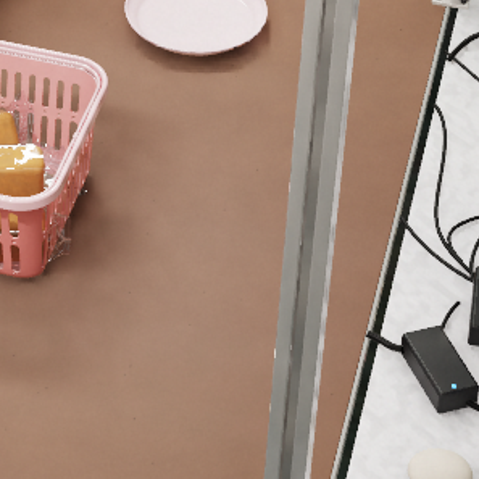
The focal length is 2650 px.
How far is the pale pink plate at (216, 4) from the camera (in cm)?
355.2
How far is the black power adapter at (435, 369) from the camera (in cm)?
297.4
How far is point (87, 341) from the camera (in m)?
3.09
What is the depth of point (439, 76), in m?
4.68
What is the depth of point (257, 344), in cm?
308.7
